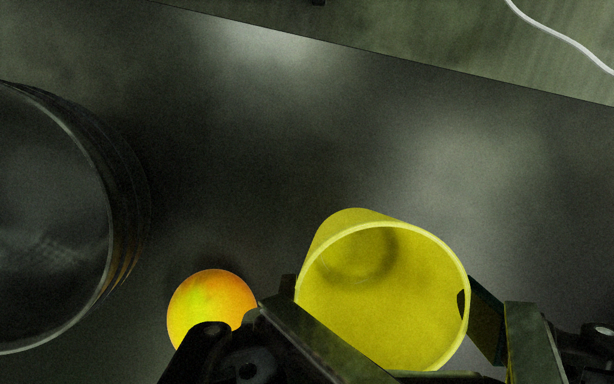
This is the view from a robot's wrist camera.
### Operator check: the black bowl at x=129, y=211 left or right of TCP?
left

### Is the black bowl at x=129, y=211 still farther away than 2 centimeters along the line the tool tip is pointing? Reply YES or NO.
YES

